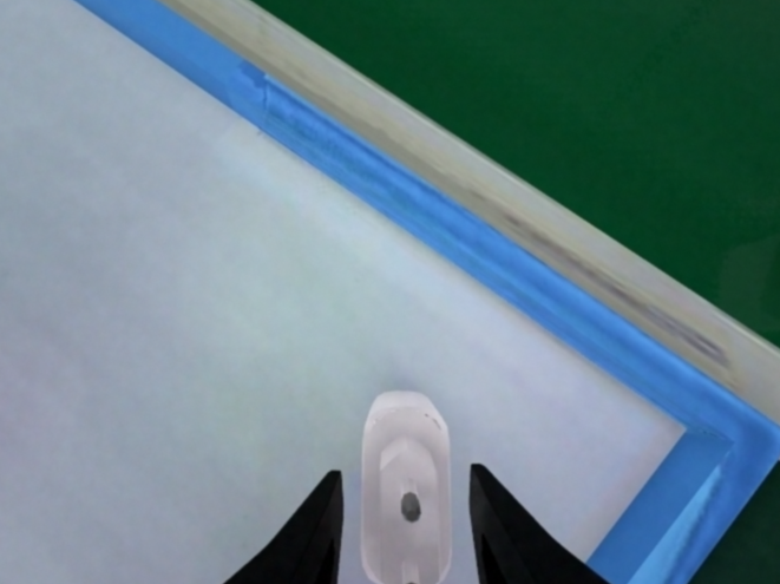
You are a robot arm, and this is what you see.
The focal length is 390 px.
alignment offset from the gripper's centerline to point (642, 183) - right: 11.7 centimeters, up: 7.0 centimeters
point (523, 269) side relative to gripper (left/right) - right
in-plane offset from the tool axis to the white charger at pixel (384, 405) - left: 0.6 centimeters, up: 0.7 centimeters
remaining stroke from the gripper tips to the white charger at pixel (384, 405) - 2.6 centimeters
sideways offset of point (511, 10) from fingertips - right: 5.8 centimeters
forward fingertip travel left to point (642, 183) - 12.0 centimeters
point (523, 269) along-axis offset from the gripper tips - 7.1 centimeters
